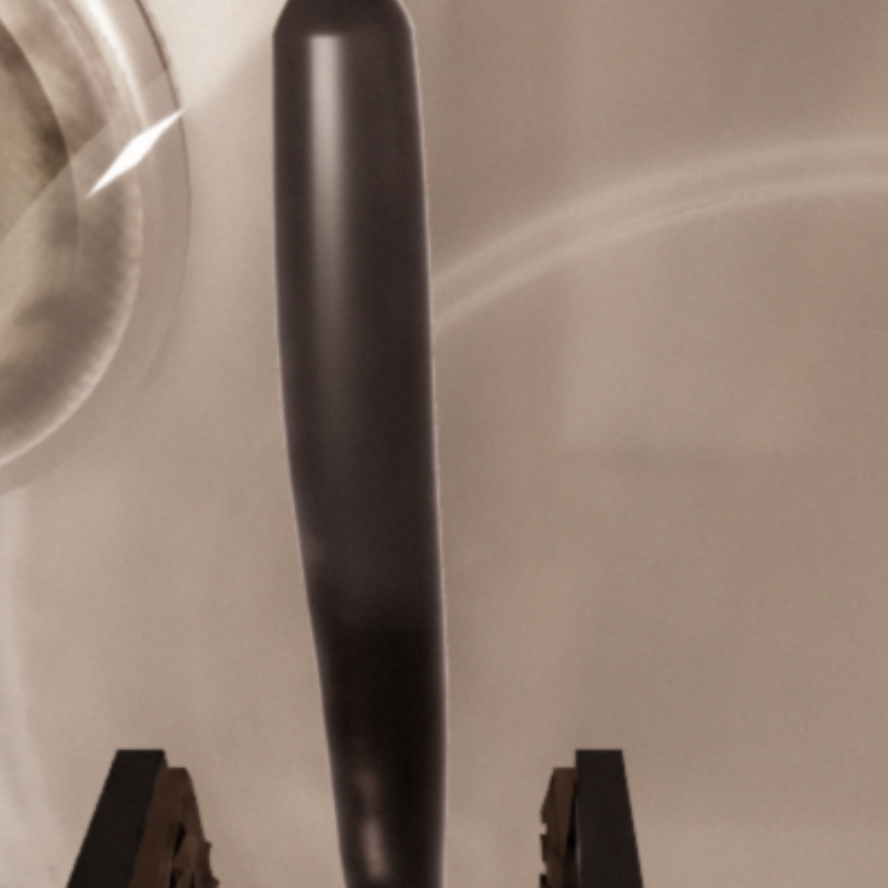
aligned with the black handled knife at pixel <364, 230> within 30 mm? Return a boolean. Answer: false
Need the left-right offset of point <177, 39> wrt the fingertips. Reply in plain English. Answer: Lining my fingers up with point <177, 39> takes a sideways move of 22 mm left.
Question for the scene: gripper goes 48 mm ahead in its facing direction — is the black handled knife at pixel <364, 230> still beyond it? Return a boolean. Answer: false
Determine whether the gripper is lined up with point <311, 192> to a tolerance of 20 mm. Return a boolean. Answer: false
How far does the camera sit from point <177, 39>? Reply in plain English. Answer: The distance between the lens and point <177, 39> is 140 mm.
